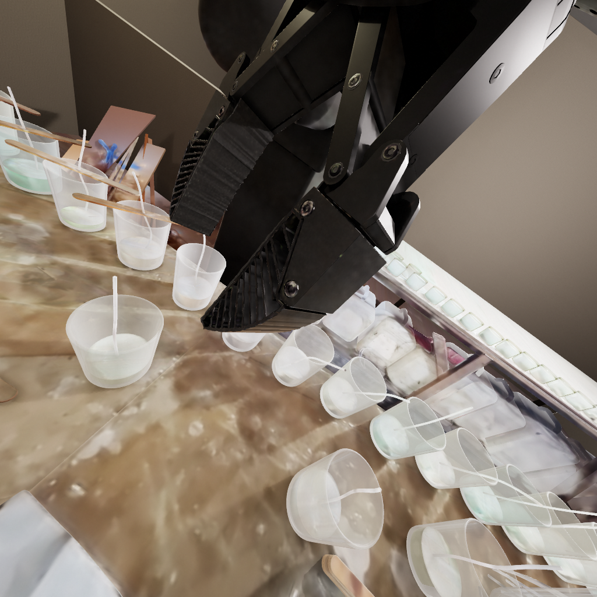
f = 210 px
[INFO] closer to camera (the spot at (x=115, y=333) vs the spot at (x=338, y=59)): The spot at (x=338, y=59).
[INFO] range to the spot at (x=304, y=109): 10.4cm.
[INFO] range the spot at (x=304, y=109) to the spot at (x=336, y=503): 30.0cm.
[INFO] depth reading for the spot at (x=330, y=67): 8.8cm.
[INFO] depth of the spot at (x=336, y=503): 19.3cm.
